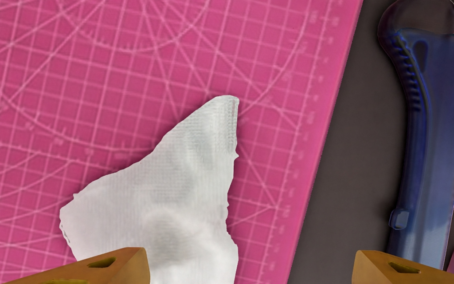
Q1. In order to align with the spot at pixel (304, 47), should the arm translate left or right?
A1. right

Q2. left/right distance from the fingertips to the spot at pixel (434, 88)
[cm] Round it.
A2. right by 9 centimeters

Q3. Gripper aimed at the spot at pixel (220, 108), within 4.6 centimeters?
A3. yep

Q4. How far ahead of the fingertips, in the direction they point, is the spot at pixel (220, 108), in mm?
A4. 85 millimeters

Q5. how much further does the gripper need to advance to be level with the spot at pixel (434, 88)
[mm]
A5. 93 millimeters

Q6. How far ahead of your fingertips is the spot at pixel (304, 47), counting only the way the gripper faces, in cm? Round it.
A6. 11 centimeters

